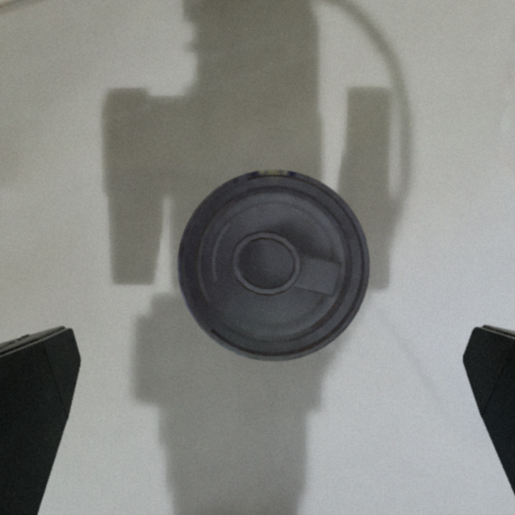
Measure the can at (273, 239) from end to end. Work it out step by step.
Real size ≈ 5.4 cm
Opposite edges: (273, 169), (273, 361)
Size in pixels = 361 - 169 = 192 px
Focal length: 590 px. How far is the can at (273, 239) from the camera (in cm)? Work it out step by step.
Depth = focal length · real size / size in pixels = 590 · 5.4 / 192 = 16.6 cm
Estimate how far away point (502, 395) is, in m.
0.115
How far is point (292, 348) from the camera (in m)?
0.169
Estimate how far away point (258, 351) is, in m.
0.168
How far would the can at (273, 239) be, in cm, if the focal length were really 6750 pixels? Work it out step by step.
Depth = focal length · real size / size in pixels = 6750 · 5.4 / 192 = 189.8 cm
